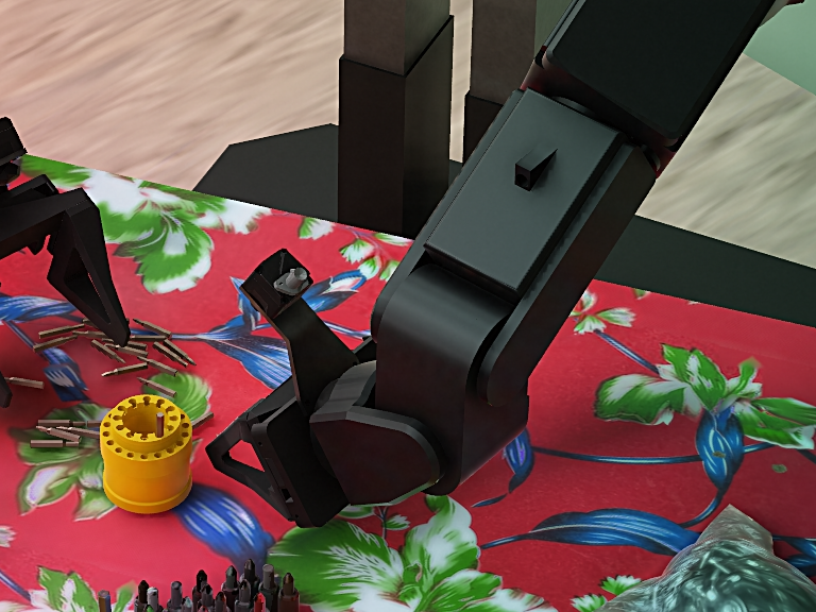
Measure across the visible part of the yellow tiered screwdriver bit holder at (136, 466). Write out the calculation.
Actual span ~ 6.5 cm
Edge pixels: (146, 395), (146, 514)
Span in pixels = 514 - 395 = 119 px
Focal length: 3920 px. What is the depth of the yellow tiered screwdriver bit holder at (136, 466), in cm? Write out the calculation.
Distance = focal length * actual span / span in pixels = 3920 * 6.5 / 119 = 214.1 cm
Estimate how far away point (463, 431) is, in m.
1.987
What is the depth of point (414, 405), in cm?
200.2
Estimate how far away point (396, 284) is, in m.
1.997
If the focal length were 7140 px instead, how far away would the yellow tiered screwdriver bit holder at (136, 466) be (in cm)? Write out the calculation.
Distance = focal length * actual span / span in pixels = 7140 * 6.5 / 119 = 390.0 cm
